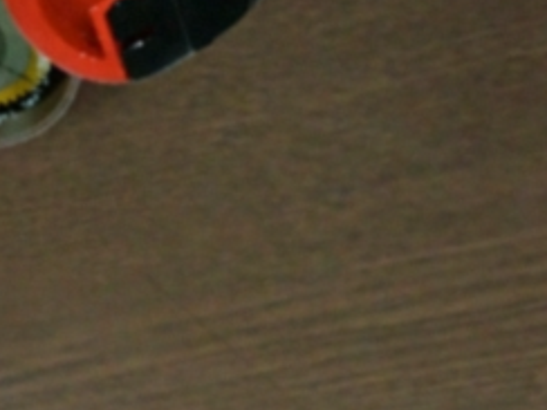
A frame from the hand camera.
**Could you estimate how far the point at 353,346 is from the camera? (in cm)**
38.0 centimeters

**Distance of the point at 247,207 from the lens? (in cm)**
34.8 centimeters

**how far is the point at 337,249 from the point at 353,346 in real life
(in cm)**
3.5 centimeters

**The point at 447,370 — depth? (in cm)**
38.7 centimeters

